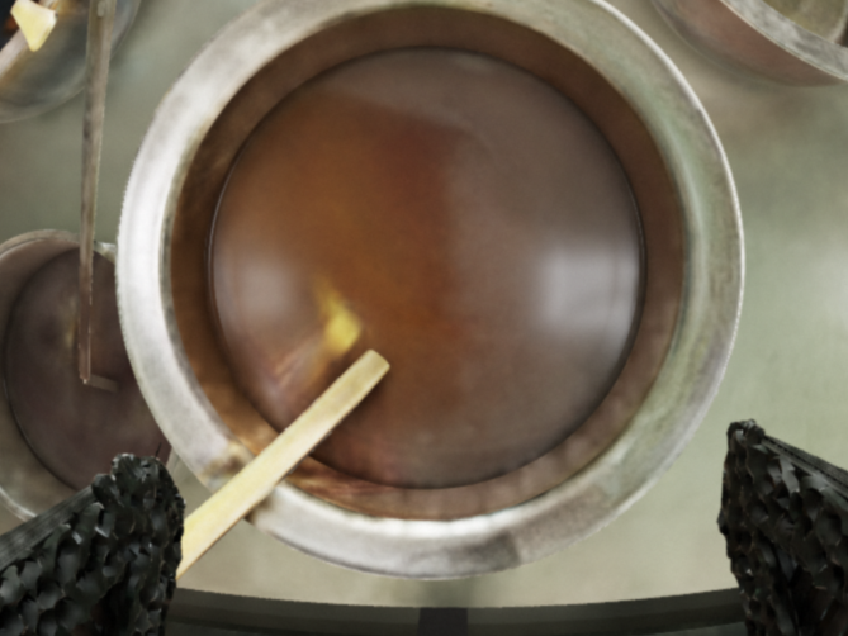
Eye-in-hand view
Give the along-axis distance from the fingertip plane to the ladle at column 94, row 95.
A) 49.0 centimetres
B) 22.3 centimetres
B

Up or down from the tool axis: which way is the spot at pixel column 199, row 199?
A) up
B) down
B

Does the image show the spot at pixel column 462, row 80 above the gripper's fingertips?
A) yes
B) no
A

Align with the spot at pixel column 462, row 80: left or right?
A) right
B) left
A

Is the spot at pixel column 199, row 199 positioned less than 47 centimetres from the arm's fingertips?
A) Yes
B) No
A

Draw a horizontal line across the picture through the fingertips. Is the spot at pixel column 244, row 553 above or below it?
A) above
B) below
B

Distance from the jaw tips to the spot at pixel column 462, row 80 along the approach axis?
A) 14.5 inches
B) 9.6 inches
B

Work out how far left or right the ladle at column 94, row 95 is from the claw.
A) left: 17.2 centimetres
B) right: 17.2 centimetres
A

